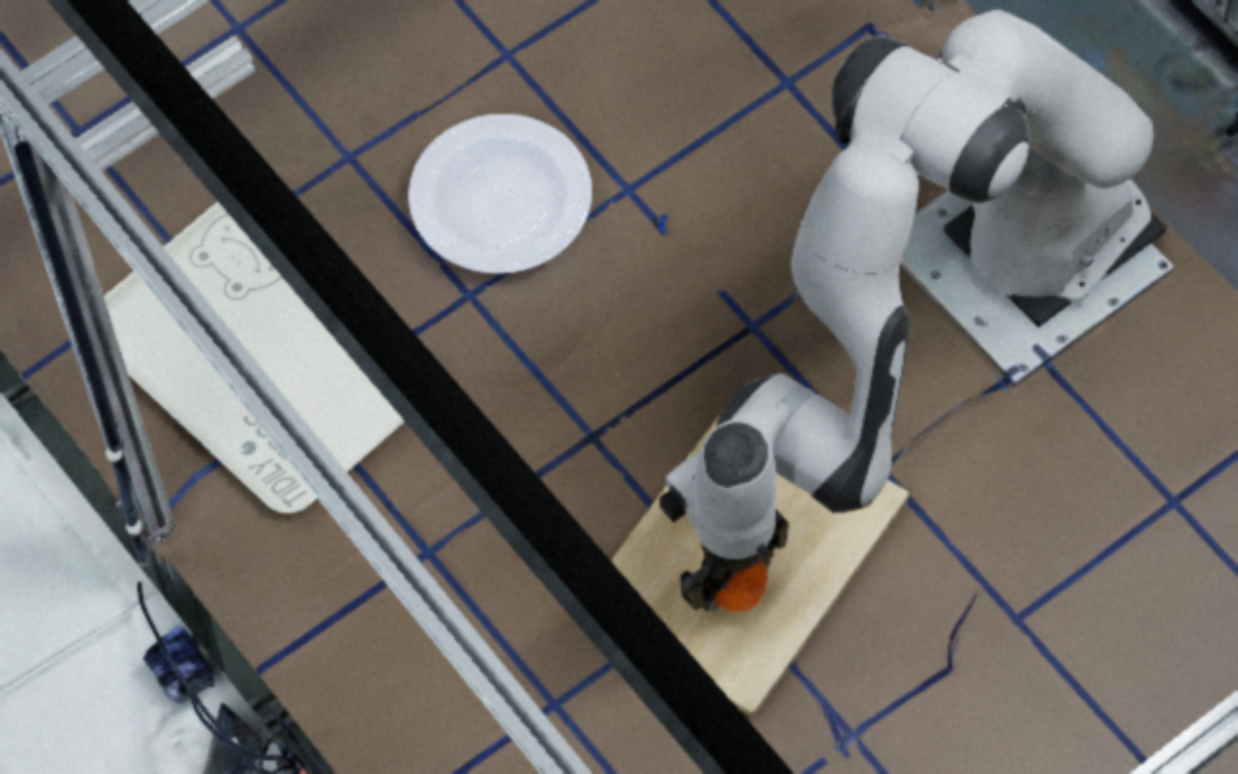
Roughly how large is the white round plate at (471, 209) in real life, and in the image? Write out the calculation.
Real size ≈ 22.0 cm
Edges: (408, 193), (591, 193)
Size in pixels = 591 - 408 = 183 px
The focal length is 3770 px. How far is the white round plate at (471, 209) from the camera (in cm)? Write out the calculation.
Distance = focal length · real size / size in pixels = 3770 · 22.0 / 183 = 453.2 cm
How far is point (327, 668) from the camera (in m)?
4.292
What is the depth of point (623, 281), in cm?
451.4
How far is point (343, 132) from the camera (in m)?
4.620
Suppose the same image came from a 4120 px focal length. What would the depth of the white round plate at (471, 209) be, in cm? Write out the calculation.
Distance = focal length · real size / size in pixels = 4120 · 22.0 / 183 = 495.3 cm
